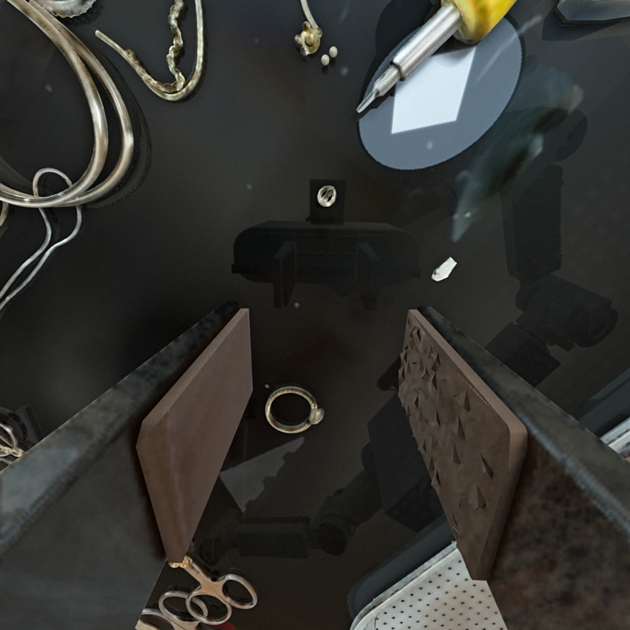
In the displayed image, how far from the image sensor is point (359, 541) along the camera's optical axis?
16.3 centimetres

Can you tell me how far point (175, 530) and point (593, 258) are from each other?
0.15 m

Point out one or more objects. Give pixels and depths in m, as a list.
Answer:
- thin grey cord (37,268): 0.120 m
- double bangle (50,25): 0.087 m
- small steel scissors (215,588): 0.173 m
- thin curved jewelry (177,95): 0.100 m
- gold ring (312,420): 0.132 m

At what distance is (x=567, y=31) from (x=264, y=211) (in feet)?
0.35

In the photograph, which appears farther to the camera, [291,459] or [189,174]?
[291,459]

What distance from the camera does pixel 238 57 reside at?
99 millimetres

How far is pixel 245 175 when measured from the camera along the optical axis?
11.0 centimetres

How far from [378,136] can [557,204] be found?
6.7 cm

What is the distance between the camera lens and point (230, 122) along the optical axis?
10.5cm

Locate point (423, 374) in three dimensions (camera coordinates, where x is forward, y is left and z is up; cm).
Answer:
(6.4, -2.2, -1.2)

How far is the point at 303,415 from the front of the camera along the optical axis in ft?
0.46

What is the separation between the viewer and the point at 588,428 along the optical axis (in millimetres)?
137

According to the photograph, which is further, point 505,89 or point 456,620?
point 456,620

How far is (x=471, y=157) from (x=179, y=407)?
0.12 m

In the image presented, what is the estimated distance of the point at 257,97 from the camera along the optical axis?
10.2 cm

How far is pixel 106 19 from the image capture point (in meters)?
0.10

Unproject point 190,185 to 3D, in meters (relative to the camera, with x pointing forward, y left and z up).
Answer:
(0.111, 0.044, 0.046)

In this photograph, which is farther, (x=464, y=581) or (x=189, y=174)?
(x=464, y=581)
